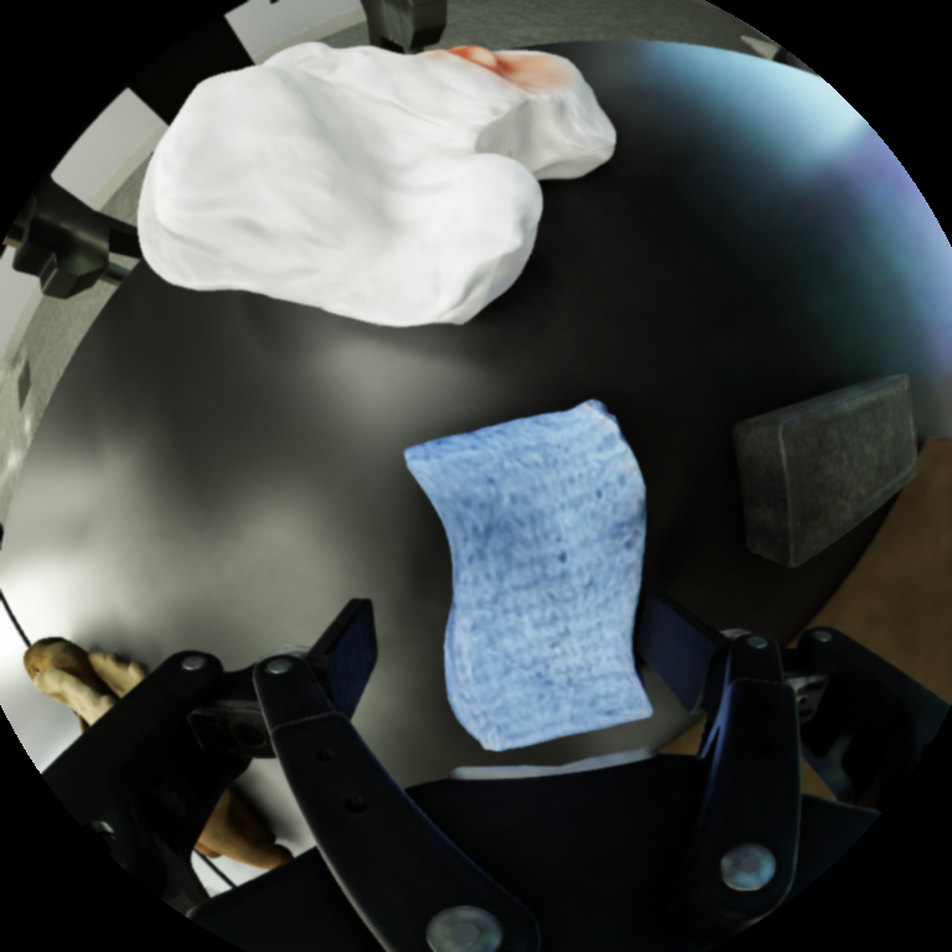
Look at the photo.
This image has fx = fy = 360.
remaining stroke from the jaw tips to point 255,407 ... 0.01 m
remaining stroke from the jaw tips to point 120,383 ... 0.01 m
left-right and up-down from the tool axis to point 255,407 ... Left by 0.09 m and up by 0.07 m
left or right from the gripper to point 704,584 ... Right
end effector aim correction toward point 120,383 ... Left by 0.19 m and up by 0.09 m
